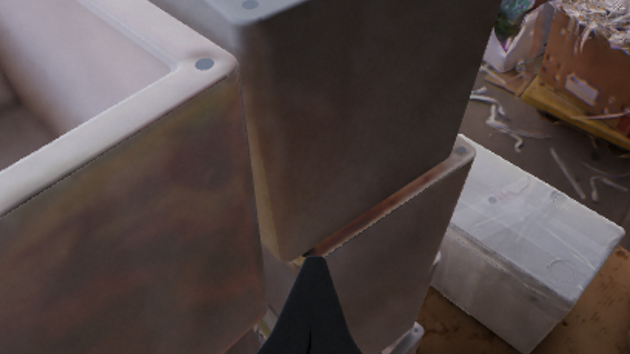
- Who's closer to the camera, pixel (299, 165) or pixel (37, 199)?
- pixel (37, 199)
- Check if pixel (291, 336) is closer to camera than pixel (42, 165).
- yes
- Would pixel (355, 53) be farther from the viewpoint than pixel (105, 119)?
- yes
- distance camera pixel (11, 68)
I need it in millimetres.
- 321 mm
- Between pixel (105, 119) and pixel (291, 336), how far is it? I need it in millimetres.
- 77 mm
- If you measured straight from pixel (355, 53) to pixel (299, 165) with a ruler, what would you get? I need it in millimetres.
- 54 mm
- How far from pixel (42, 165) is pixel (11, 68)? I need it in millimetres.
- 234 mm
